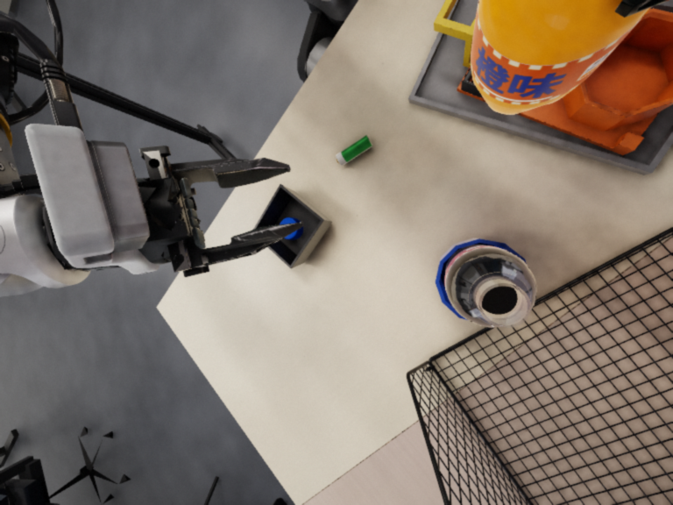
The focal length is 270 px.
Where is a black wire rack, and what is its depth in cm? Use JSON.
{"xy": [579, 278], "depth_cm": 25.4}
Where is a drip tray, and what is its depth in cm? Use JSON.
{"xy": [643, 160], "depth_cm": 23.3}
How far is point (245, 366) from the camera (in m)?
0.419
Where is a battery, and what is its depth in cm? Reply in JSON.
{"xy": [343, 158], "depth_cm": 32.5}
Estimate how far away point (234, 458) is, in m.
1.504
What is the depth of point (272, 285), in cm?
39.1
